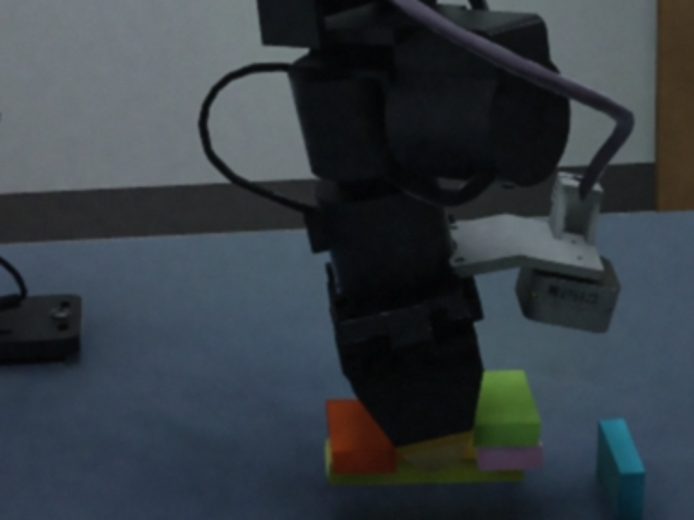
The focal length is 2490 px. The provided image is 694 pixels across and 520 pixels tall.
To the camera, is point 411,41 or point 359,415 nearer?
point 411,41

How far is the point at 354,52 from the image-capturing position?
1102mm

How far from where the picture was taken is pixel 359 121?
3.593 ft

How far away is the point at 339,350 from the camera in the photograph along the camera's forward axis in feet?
3.697

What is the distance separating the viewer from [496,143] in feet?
3.420

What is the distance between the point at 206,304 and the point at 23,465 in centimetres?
23.3

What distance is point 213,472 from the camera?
1.250 m

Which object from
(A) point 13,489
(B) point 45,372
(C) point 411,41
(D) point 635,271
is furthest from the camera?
(D) point 635,271

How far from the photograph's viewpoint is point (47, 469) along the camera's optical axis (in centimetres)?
126.0

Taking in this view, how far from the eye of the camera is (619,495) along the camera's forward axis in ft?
3.832

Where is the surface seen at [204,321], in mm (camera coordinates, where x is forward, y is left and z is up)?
(1445, 82, -35)

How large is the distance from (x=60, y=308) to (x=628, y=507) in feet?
1.320

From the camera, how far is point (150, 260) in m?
1.544

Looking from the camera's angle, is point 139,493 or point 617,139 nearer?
point 617,139

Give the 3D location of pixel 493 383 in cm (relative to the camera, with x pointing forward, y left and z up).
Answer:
(119.5, -7.0, -5.9)

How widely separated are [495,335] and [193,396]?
182 millimetres

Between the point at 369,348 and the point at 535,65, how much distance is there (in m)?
0.176
